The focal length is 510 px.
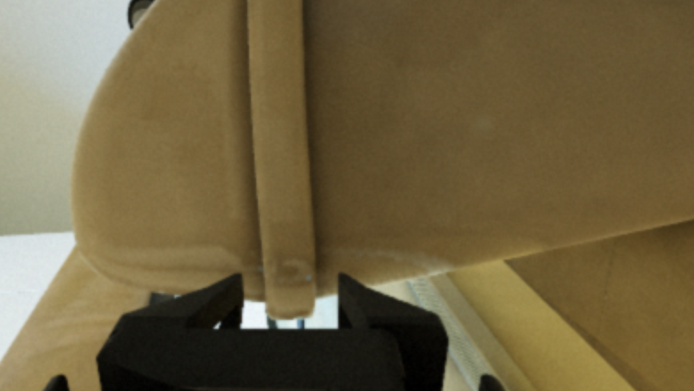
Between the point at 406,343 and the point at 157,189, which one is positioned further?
the point at 157,189

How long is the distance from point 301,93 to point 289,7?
3.4cm

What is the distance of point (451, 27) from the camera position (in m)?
0.238

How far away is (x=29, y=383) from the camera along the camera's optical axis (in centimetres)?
42.8

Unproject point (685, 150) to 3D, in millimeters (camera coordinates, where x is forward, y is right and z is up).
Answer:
(282, 175, 23)

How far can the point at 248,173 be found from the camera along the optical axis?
21.2 cm

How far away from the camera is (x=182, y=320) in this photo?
0.124 meters

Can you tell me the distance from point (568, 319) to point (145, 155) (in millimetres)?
377

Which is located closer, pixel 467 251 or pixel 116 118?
pixel 116 118

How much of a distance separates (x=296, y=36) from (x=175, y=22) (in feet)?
0.171

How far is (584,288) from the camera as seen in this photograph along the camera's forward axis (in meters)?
0.423

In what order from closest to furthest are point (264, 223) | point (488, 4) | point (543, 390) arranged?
point (264, 223) < point (488, 4) < point (543, 390)

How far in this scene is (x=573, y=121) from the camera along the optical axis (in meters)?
0.258

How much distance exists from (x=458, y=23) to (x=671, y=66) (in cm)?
12.2

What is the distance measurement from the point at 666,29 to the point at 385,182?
0.173 m

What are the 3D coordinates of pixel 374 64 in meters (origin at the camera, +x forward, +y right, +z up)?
(0.225, 0.012, 0.056)

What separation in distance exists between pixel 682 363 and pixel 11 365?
21.11 inches

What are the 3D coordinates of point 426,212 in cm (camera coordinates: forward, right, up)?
(23.5, 3.5, -0.8)

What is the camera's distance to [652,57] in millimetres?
274

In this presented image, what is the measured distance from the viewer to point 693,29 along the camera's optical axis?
11.18 inches

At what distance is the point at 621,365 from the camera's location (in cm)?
38.5

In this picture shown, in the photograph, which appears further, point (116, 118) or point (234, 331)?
point (116, 118)

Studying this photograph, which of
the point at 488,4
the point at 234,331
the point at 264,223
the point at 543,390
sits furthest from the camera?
the point at 543,390
